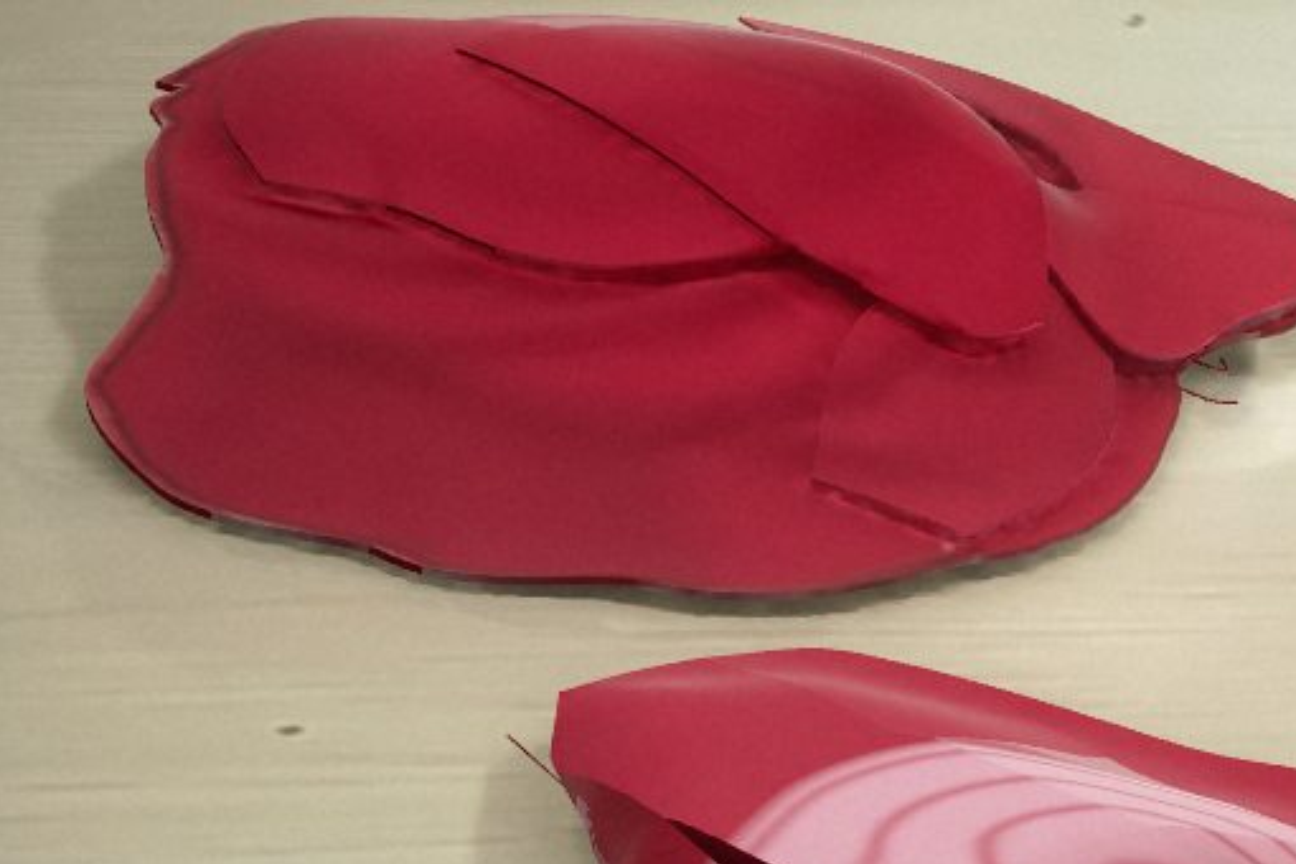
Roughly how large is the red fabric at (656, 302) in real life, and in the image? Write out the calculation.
Real size ≈ 17.6 cm
Opposite edges: (160, 268), (1229, 343)
Size in the image = √((1229 - 160)² + (343 - 268)²) = 1072 px
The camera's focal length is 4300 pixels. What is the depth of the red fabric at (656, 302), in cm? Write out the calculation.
Distance from the camera = focal length · real size / size in the image = 4300 · 17.6 / 1072 = 70.6 cm
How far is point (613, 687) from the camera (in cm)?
60.3
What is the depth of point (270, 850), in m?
0.59
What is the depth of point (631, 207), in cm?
68.5
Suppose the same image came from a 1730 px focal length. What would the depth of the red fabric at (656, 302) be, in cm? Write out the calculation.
Distance from the camera = focal length · real size / size in the image = 1730 · 17.6 / 1072 = 28.4 cm
